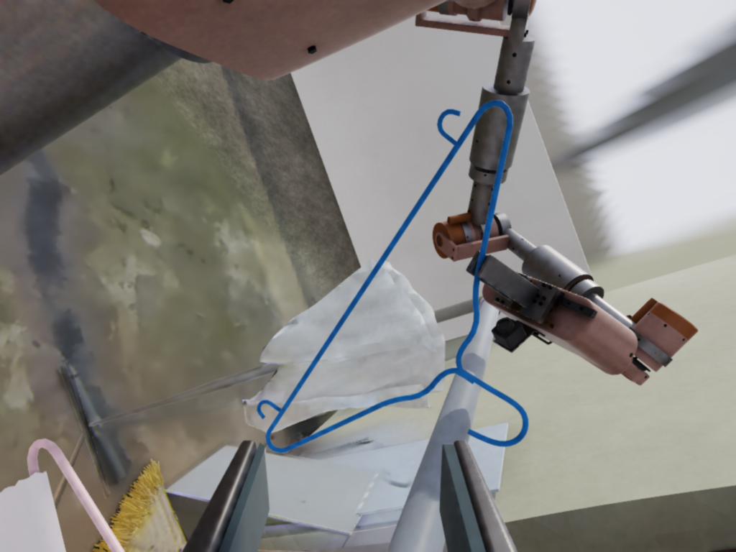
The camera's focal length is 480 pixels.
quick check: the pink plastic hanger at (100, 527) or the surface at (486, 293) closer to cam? That's the pink plastic hanger at (100, 527).
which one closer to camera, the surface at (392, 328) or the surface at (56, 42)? I'd say the surface at (56, 42).
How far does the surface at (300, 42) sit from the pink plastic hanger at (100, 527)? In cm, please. Best guess: 35 centimeters.
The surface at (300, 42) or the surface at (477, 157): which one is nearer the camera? The surface at (300, 42).
